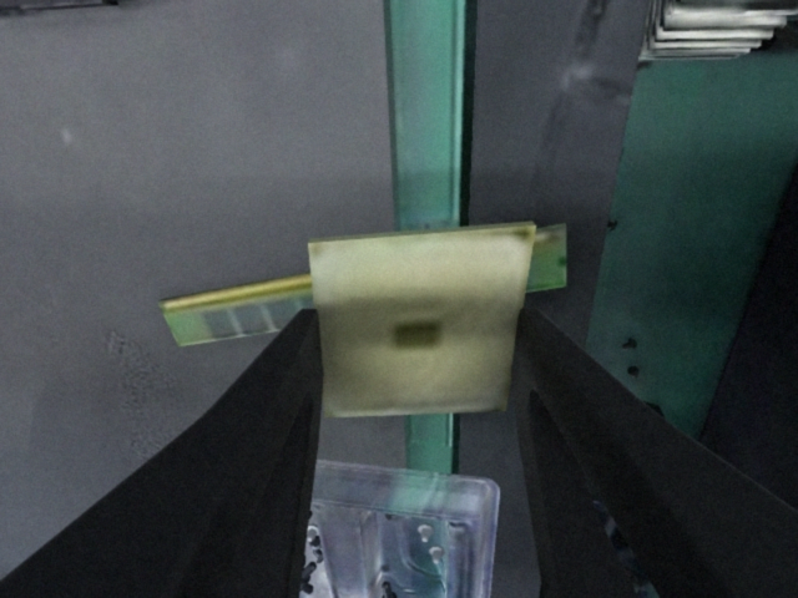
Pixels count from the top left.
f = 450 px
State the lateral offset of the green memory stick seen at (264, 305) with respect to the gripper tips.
I'd say 1.8 in left.
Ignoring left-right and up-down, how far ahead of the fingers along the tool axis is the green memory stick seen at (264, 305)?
Roughly 1.7 in.
